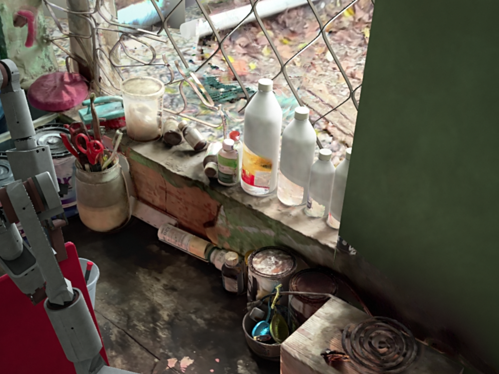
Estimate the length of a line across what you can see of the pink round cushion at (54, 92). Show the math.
Real span ≈ 16.4 cm
Edges: (27, 92), (89, 92)
Span in pixels = 89 − 27 = 62 px
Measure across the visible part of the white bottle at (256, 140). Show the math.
Real span ≈ 8.4 cm
Edges: (243, 140), (279, 142)
Span in pixels = √((279 − 243)² + (142 − 140)²) = 36 px
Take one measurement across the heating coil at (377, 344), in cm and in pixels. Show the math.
Real span ≈ 14.9 cm
Edges: (342, 334), (416, 356)
Span in pixels = √((416 − 342)² + (356 − 334)²) = 77 px
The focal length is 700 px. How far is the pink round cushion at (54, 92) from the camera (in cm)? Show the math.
Depth = focal length × real span ÷ span in pixels = 700 × 16.4 ÷ 62 = 185.2 cm
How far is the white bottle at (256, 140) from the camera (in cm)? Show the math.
Depth = focal length × real span ÷ span in pixels = 700 × 8.4 ÷ 36 = 163.3 cm
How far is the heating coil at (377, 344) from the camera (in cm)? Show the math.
Depth = focal length × real span ÷ span in pixels = 700 × 14.9 ÷ 77 = 135.5 cm
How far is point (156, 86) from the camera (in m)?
1.785
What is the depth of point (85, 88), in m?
1.955
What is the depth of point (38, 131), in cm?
185.3
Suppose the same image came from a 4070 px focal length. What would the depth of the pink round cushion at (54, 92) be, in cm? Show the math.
Depth = focal length × real span ÷ span in pixels = 4070 × 16.4 ÷ 62 = 1076.6 cm
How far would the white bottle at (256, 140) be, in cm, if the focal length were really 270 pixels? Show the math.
Depth = focal length × real span ÷ span in pixels = 270 × 8.4 ÷ 36 = 63.0 cm
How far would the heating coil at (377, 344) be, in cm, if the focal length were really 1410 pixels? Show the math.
Depth = focal length × real span ÷ span in pixels = 1410 × 14.9 ÷ 77 = 272.8 cm
